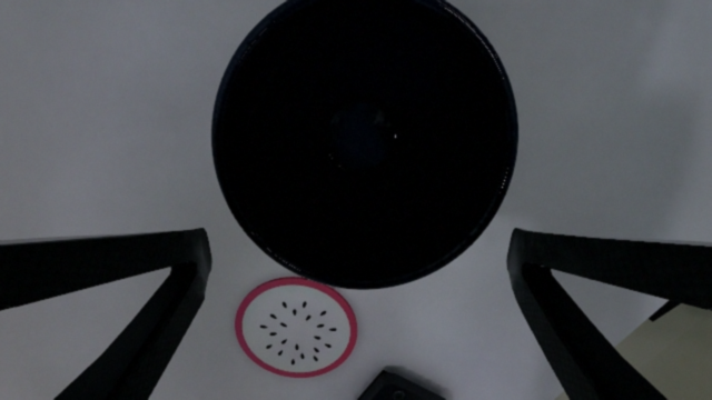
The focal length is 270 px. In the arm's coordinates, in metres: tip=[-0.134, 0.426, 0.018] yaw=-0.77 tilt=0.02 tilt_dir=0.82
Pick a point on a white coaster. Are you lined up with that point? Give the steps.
White coaster: at (270, 321)
Spot straight below the gripper: (356, 189)
Offset right in the image: about -0.068 m
Offset up in the image: about -0.115 m
Image right, in the arm's axes = (cos(yaw), sin(yaw)) = (cos(-0.77), sin(-0.77)) = (0.718, -0.696)
Image up, in the arm's axes = (-sin(yaw), cos(yaw)) = (0.696, 0.718)
Move = offset right * image right + offset up * image up = -0.068 * (0.718, -0.696) + (-0.115) * (0.696, 0.718) = (-0.129, -0.035) m
Goal = tip + move = (-0.134, 0.426) + (-0.129, -0.035) = (-0.263, 0.391) m
Length of the move = sqrt((-0.129)^2 + (-0.035)^2) = 0.134 m
Lined up (within 0.02 m)? 0.134 >= 0.02, so no
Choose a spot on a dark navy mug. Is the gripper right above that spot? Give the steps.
Dark navy mug: at (412, 145)
Spot straight below the gripper: (356, 189)
Offset right in the image: about 0.031 m
Offset up in the image: about 0.026 m
Image right, in the arm's axes = (cos(yaw), sin(yaw)) = (cos(-0.77), sin(-0.77)) = (0.718, -0.696)
Image up, in the arm's axes = (-sin(yaw), cos(yaw)) = (0.696, 0.718)
Move = offset right * image right + offset up * image up = 0.031 * (0.718, -0.696) + 0.026 * (0.696, 0.718) = (0.040, -0.003) m
Goal = tip + move = (-0.134, 0.426) + (0.040, -0.003) = (-0.094, 0.423) m
Length of the move = sqrt(0.040^2 + (-0.003)^2) = 0.040 m
Lined up (within 0.02 m)? 0.040 >= 0.02, so no
